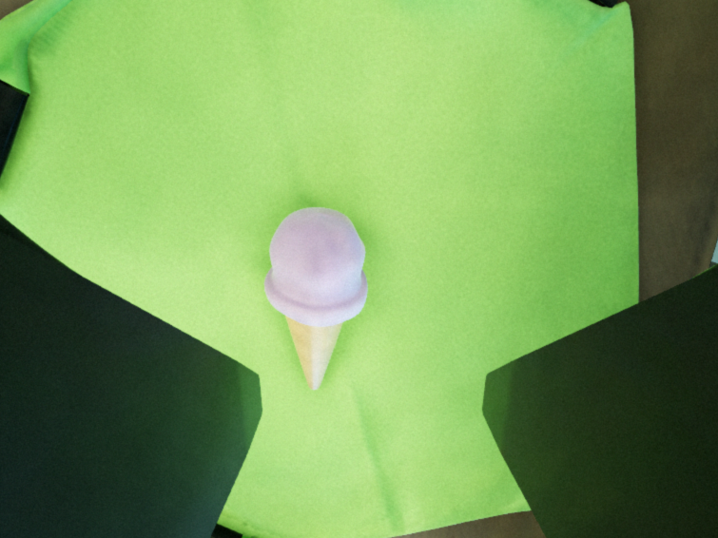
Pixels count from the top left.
Of the purple ice cream cone seen at (307, 264) and the surface at (223, 482), nearest the camera position is the surface at (223, 482).
Of the surface at (274, 533) and the surface at (459, 50), the one farther from the camera is the surface at (274, 533).
The surface at (106, 99) sits 14.7 centimeters from the camera.
From where the picture was taken, the surface at (497, 102) is about 15.1 centimeters away.
In terms of distance to the camera, between the surface at (71, 453) and the surface at (145, 156) the larger belongs to the surface at (145, 156).
The straight-line distance between the purple ice cream cone seen at (307, 264) and the surface at (274, 533) is 17.9 centimeters.
